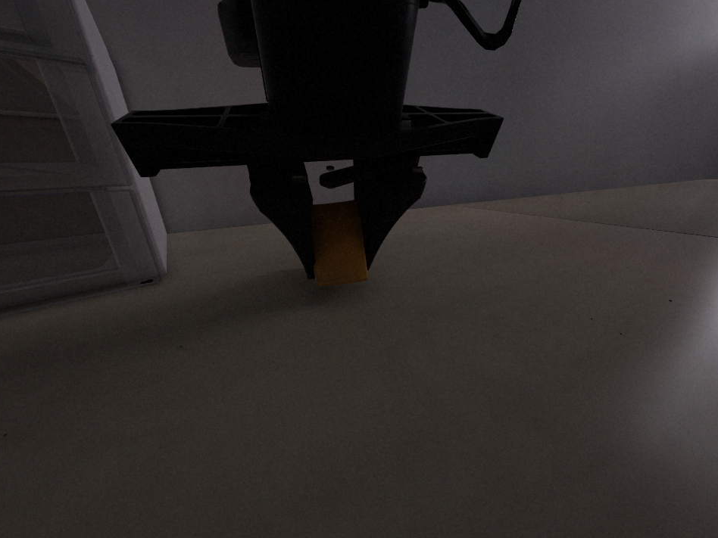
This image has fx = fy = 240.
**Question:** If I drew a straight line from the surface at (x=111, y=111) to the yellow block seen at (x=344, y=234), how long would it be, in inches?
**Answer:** Somewhere around 7.4 inches.

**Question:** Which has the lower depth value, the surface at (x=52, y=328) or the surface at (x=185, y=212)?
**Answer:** The surface at (x=52, y=328) is closer to the camera.

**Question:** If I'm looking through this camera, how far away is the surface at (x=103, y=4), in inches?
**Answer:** Around 11.1 inches.

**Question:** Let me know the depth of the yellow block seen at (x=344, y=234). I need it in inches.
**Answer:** I'd estimate 5.8 inches.

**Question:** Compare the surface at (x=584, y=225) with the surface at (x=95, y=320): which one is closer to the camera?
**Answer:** The surface at (x=95, y=320) is nearer the lens.

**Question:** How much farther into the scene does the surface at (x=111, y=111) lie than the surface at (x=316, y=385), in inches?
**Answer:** Roughly 2.8 inches farther from the camera.

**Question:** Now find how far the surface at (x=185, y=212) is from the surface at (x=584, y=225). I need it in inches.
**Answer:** Roughly 22.7 inches in a straight line.

